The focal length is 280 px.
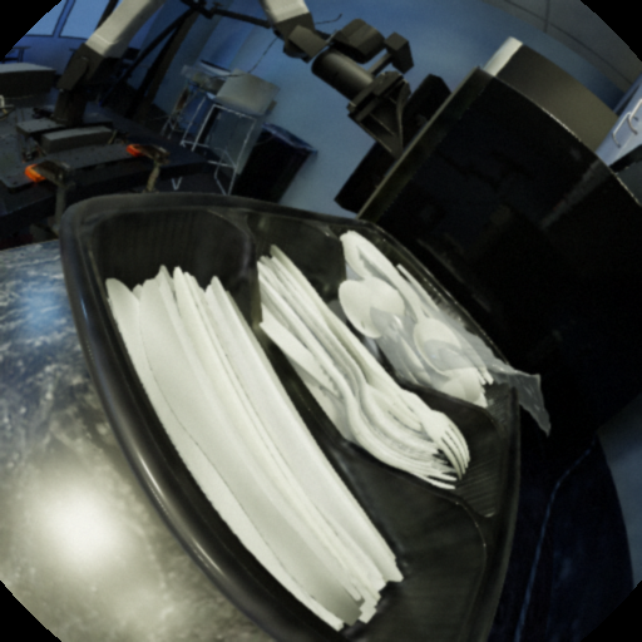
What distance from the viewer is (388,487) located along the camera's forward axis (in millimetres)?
118

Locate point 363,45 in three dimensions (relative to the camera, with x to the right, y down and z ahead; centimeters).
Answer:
(6.2, -40.6, 27.6)

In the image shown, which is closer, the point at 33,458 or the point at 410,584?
the point at 33,458

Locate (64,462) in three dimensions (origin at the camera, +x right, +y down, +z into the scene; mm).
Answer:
(-111, 61, 76)

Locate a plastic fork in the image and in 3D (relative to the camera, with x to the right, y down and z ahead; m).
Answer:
[314, 368], at (-0.004, 0.025, 0.152)

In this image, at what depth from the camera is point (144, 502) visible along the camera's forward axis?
8.9 centimetres

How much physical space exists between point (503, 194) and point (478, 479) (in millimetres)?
302

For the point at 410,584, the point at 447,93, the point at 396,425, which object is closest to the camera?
the point at 410,584

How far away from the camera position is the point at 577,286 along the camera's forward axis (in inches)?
9.26

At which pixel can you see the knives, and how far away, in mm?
(305, 447), 112 mm

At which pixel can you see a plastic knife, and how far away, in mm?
(167, 375), 96 mm

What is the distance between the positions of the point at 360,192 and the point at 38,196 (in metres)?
0.525

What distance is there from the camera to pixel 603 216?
0.195m

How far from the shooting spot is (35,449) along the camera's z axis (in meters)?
0.070

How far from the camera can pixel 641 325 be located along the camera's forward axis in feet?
0.607

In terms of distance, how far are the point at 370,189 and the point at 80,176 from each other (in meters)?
0.504

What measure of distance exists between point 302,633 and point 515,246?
0.367 m

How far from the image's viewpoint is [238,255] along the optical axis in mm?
145

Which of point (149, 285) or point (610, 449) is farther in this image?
point (610, 449)

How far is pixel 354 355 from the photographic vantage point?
17.9 cm
